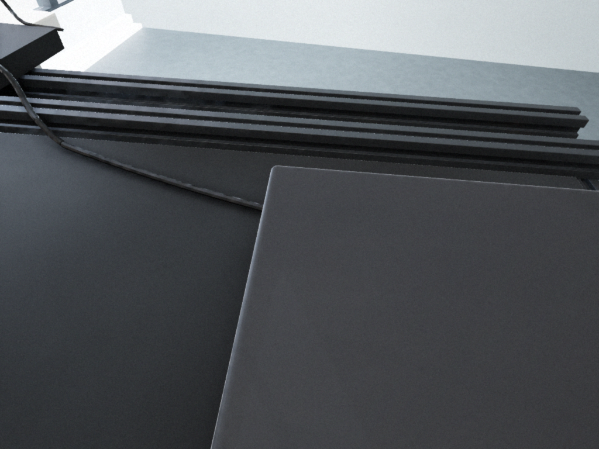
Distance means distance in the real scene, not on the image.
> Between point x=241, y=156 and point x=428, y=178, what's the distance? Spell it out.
two hundred one millimetres
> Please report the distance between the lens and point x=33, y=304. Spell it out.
two hundred fifty-one millimetres
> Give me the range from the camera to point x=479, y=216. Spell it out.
two hundred twenty-nine millimetres
